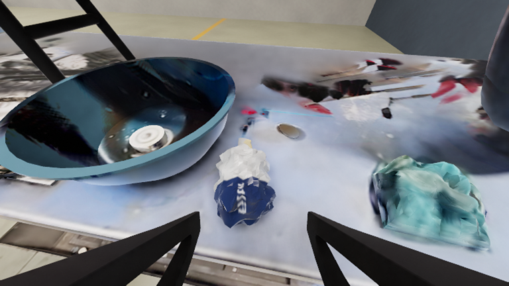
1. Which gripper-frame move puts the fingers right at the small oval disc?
5.8cm to the right; 4.5cm up; 15.0cm forward
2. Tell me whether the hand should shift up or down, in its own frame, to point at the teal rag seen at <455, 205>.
down
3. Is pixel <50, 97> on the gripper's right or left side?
left
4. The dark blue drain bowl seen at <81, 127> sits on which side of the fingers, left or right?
left
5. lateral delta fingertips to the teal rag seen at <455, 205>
19.3cm to the right
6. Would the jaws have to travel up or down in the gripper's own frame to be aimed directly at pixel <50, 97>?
up
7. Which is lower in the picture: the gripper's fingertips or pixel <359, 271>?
pixel <359, 271>
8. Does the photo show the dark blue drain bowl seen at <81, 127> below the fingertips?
no
